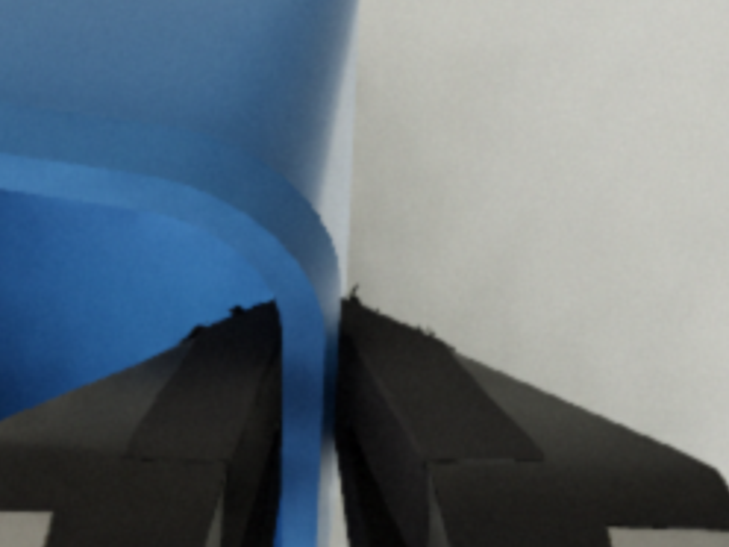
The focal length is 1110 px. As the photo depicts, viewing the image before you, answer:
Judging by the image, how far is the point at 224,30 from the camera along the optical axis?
5.91 inches

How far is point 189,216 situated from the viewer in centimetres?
11.7

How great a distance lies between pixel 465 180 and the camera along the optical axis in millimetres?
292

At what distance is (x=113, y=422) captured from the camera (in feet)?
0.324

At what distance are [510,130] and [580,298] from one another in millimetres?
49

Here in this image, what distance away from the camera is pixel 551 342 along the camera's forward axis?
0.303 metres

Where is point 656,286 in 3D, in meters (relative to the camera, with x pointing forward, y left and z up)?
(0.294, -0.076, -0.003)

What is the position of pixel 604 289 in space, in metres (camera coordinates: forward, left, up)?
(0.296, -0.063, -0.004)

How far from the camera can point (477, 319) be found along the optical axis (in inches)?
11.94

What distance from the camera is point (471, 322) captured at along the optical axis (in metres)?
0.304

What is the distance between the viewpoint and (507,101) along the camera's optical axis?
28.5 centimetres

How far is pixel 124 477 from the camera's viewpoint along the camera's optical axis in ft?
0.290

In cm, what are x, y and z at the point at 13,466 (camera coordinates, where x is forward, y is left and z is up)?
(8.8, 2.9, -1.6)

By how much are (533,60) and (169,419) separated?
0.203 m

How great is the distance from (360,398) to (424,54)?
17.3cm

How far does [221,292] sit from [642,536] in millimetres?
158
